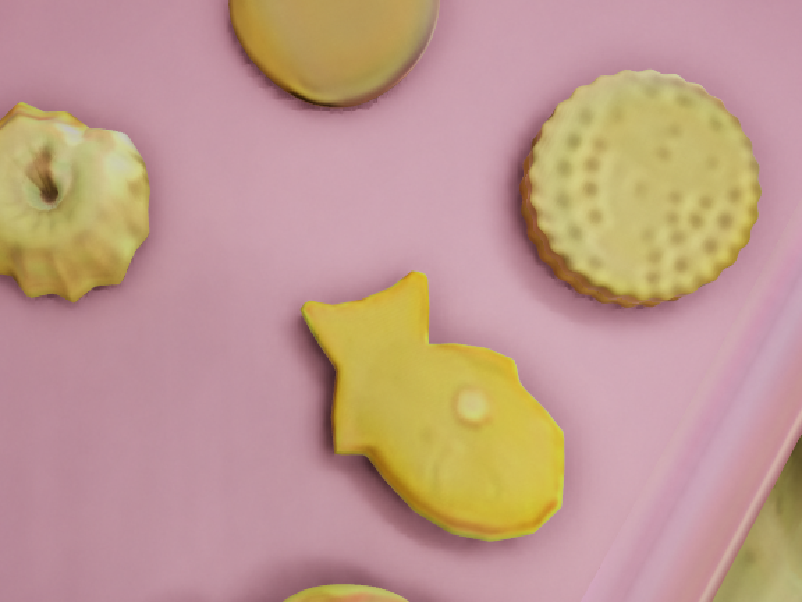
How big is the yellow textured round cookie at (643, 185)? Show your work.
Physical size ~ 4.8 cm
Opposite edges: (572, 286), (709, 94)
Apparent size = sqrt((709 - 572)**2 + (286 - 94)**2) = 236 px
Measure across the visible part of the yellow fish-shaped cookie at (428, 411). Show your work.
Physical size ~ 6.3 cm
Opposite edges: (314, 301), (544, 523)
Apparent size = sqrt((544 - 314)**2 + (523 - 301)**2) = 320 px
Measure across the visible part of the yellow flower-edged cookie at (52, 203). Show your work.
Physical size ~ 3.6 cm
Opposite edges: (21, 288), (83, 124)
Apparent size = sqrt((83 - 21)**2 + (288 - 124)**2) = 175 px
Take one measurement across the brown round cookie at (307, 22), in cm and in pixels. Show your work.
Physical size ~ 4.3 cm
Opposite edges: (231, 22), (436, 22)
Apparent size = 436 - 231 = 205 px
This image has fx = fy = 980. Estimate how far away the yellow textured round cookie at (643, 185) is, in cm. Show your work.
Depth = focal length * physical size / apparent size = 980 * 4.8 / 236 = 19.9 cm
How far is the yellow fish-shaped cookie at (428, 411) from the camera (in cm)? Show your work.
Depth = focal length * physical size / apparent size = 980 * 6.3 / 320 = 19.3 cm
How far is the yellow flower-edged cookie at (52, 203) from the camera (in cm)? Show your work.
Depth = focal length * physical size / apparent size = 980 * 3.6 / 175 = 20.2 cm
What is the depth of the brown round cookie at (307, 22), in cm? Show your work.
Depth = focal length * physical size / apparent size = 980 * 4.3 / 205 = 20.6 cm
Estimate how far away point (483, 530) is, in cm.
19.1
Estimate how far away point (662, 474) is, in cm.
20.5
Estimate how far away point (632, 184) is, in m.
0.197
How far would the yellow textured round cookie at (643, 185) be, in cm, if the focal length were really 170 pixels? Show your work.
Depth = focal length * physical size / apparent size = 170 * 4.8 / 236 = 3.5 cm
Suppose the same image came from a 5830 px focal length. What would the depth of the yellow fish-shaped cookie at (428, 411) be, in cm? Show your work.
Depth = focal length * physical size / apparent size = 5830 * 6.3 / 320 = 114.8 cm
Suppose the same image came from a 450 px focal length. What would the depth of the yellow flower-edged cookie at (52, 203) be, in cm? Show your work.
Depth = focal length * physical size / apparent size = 450 * 3.6 / 175 = 9.3 cm
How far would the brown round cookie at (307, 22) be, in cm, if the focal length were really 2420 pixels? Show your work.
Depth = focal length * physical size / apparent size = 2420 * 4.3 / 205 = 50.8 cm
